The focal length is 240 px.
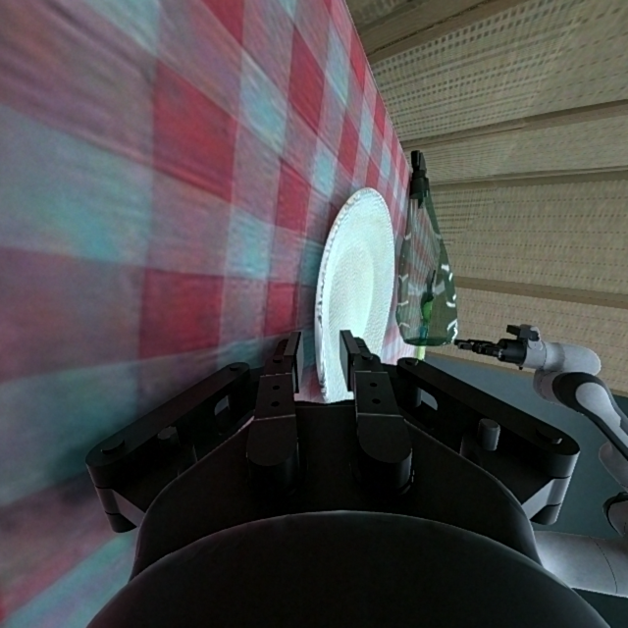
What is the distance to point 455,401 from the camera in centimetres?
8.3

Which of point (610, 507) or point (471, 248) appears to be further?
point (471, 248)

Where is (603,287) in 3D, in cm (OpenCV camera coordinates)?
(124.7, -11.2, 105.2)

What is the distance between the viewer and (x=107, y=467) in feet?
0.206

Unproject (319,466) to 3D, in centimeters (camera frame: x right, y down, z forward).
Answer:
(0.1, 3.8, 6.1)

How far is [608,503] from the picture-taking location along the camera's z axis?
701 millimetres

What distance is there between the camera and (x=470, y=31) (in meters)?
0.411

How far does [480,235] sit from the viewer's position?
1.204 meters

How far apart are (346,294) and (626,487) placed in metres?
0.995

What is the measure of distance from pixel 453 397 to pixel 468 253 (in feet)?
4.704

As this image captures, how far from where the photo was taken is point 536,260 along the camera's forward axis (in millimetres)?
1133

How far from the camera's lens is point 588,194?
971 mm

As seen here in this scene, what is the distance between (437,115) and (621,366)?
1442 mm

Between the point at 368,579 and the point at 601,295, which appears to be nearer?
the point at 368,579

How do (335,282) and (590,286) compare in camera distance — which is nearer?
(335,282)

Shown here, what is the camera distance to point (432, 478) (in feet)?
0.186

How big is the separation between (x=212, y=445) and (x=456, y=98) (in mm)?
840
